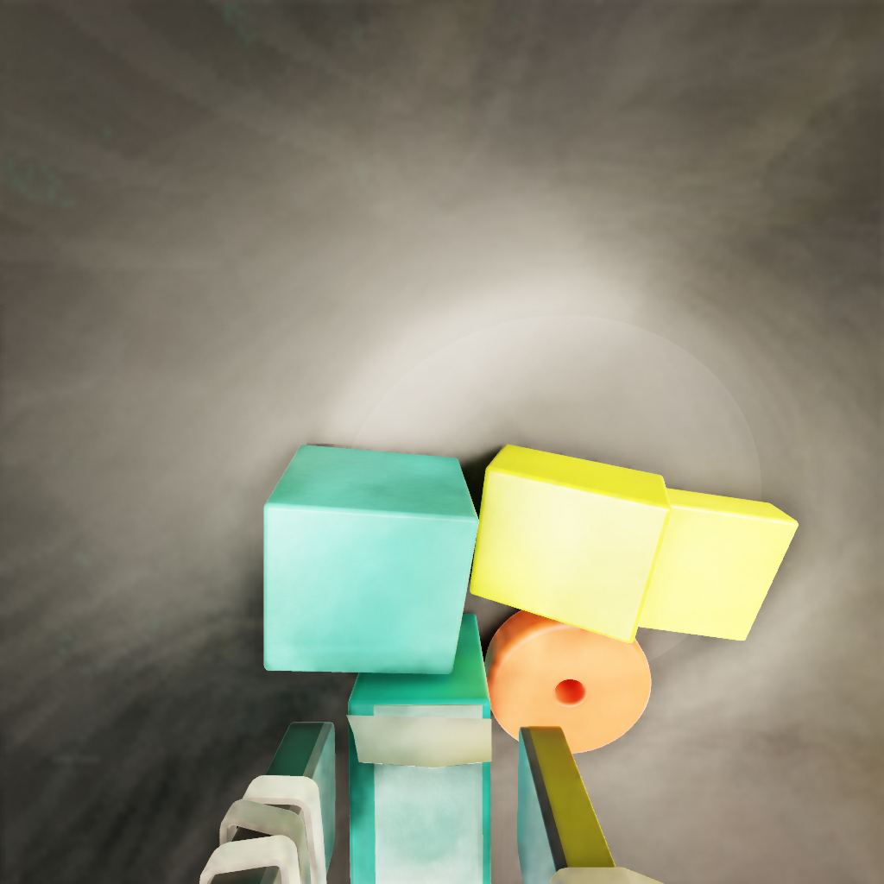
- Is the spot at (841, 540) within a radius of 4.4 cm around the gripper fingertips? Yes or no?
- no
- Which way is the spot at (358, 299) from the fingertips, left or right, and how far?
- 12 mm to the left or so.
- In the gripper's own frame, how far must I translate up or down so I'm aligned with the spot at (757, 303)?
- It's 80 mm up in the gripper's frame.
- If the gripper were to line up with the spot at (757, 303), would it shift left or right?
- From what I can see, right.
